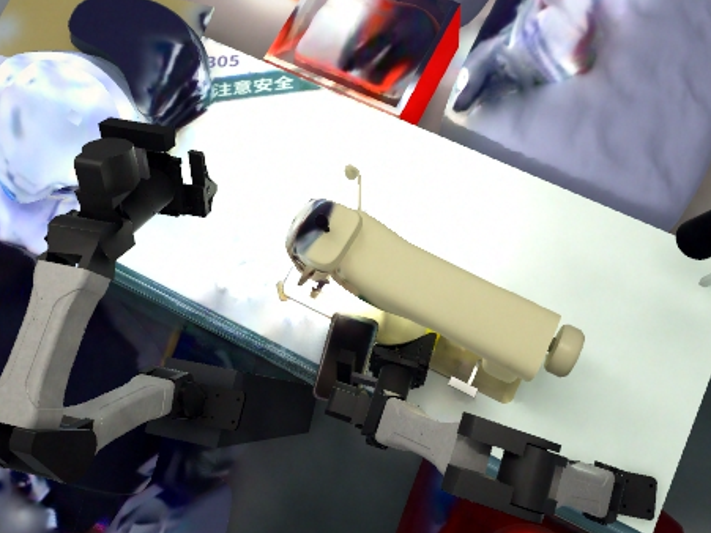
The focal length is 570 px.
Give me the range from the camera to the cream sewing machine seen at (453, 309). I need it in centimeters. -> Roughly 83.6 centimetres from the viewpoint.
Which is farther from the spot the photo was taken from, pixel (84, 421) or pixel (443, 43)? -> Pixel (443, 43) is more distant.
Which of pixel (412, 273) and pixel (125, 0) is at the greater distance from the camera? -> It would be pixel (125, 0).
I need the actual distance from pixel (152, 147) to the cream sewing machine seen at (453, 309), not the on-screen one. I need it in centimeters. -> Somewhere around 47.0 centimetres.
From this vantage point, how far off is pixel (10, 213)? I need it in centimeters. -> Roughly 121.7 centimetres from the viewpoint.
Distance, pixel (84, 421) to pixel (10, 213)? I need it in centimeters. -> Around 67.5 centimetres.
